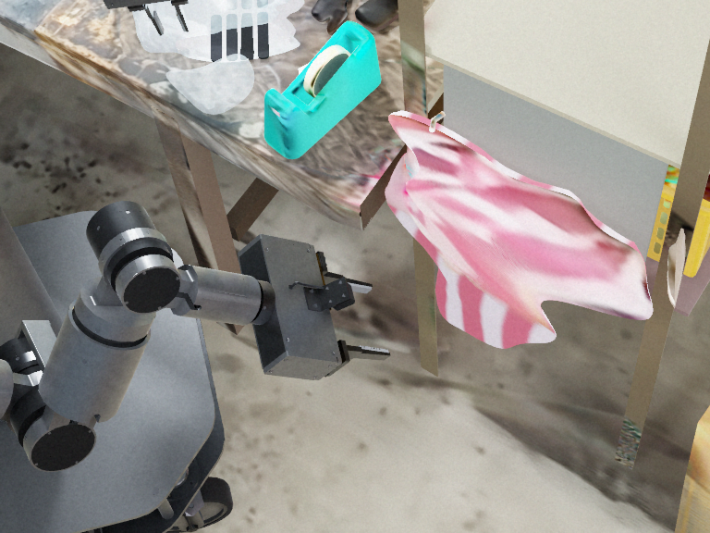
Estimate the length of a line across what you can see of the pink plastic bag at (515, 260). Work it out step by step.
True span ~ 41.4 cm
Edge pixels: (385, 194), (629, 319)
Span in the image = sqrt((629 - 385)**2 + (319 - 194)**2) = 274 px
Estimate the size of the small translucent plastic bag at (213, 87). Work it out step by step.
True span ~ 11.1 cm
Edge pixels: (184, 95), (254, 76)
Span in the image = sqrt((254 - 184)**2 + (95 - 76)**2) = 73 px
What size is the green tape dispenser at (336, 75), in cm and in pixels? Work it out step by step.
True span ~ 21.9 cm
Edge pixels: (265, 140), (375, 41)
Span in the image = sqrt((375 - 265)**2 + (140 - 41)**2) = 148 px
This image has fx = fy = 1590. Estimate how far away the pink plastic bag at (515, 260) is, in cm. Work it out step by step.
Depth = focal length * true span / span in the image = 1590 * 41.4 / 274 = 240.2 cm
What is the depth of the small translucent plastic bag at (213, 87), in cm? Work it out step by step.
Depth = focal length * true span / span in the image = 1590 * 11.1 / 73 = 241.8 cm
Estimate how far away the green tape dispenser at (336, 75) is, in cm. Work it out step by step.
Depth = focal length * true span / span in the image = 1590 * 21.9 / 148 = 235.3 cm
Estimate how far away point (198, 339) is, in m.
2.672
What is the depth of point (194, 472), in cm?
268.3
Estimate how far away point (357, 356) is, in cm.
172.6
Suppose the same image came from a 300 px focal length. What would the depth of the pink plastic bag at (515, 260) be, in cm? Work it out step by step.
Depth = focal length * true span / span in the image = 300 * 41.4 / 274 = 45.3 cm
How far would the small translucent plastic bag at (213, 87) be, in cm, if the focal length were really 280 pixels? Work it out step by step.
Depth = focal length * true span / span in the image = 280 * 11.1 / 73 = 42.6 cm
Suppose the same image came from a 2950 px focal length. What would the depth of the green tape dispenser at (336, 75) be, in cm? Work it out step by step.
Depth = focal length * true span / span in the image = 2950 * 21.9 / 148 = 436.5 cm
